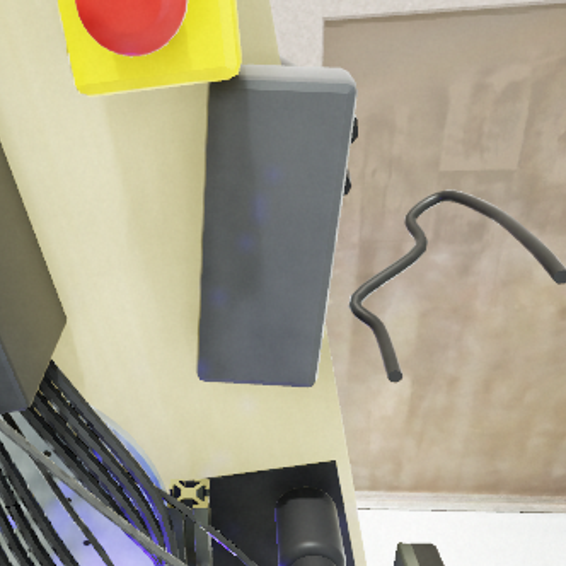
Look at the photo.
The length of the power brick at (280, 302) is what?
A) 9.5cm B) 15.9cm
B
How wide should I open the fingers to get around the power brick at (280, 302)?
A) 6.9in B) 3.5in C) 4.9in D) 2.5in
D
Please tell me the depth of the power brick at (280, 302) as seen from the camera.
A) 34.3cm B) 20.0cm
A
